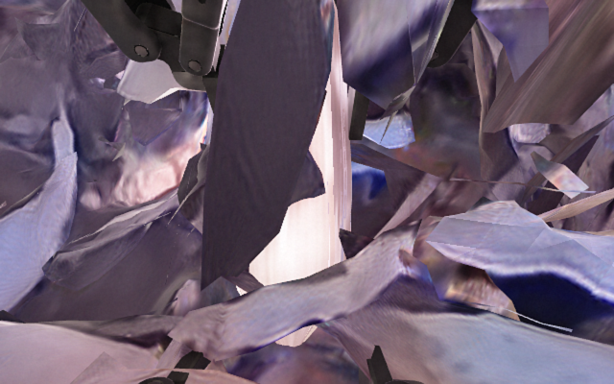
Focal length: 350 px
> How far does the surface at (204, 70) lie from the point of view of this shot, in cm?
13.3 cm.
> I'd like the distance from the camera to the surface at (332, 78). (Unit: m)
0.159 m.
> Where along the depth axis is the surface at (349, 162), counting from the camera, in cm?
16.5 cm.
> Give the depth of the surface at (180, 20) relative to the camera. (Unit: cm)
13.3 cm.
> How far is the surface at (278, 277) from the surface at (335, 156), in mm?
57 mm.
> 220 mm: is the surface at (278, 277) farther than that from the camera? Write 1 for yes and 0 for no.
0
